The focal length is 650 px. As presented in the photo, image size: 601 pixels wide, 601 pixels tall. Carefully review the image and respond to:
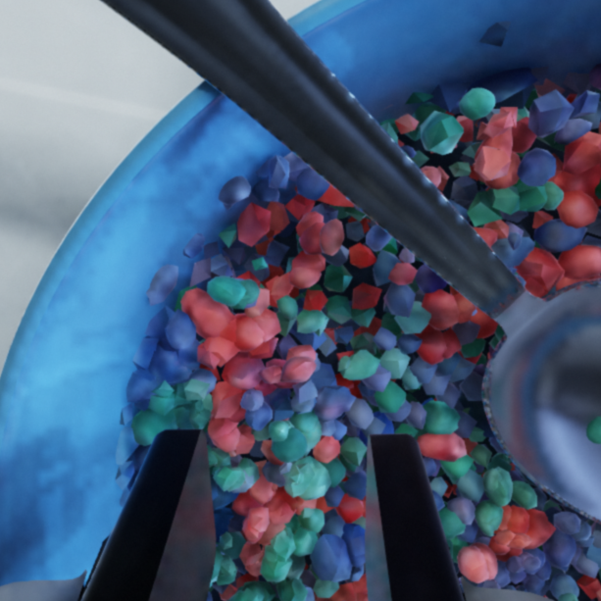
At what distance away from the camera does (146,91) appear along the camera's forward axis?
0.444ft

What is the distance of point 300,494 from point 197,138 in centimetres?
6.8

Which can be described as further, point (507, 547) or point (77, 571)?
point (507, 547)

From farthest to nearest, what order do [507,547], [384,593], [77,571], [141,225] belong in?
[507,547]
[77,571]
[141,225]
[384,593]

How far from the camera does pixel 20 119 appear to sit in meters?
0.137

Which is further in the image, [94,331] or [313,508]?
[313,508]

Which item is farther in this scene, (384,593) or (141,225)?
(141,225)

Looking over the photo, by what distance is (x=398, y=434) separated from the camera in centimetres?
8.6

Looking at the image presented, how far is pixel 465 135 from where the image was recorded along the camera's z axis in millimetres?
103

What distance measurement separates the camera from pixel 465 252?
8.6 cm

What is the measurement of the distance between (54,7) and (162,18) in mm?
81

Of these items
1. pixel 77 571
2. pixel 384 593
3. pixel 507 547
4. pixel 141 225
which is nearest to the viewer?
pixel 384 593

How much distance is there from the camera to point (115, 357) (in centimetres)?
10.3

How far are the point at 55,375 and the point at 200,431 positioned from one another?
0.022 metres

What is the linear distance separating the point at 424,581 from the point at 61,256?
5.3 centimetres

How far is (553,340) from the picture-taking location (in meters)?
0.118

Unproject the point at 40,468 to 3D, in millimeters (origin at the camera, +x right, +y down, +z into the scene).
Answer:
(-38, 24, 97)

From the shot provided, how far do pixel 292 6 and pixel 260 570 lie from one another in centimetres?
10.9

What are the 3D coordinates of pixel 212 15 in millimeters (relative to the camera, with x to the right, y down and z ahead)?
(-9, -29, 65)

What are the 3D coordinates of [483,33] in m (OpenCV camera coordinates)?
(0.025, -0.036, 0.087)

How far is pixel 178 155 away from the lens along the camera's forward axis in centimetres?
8.0

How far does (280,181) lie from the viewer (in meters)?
0.096
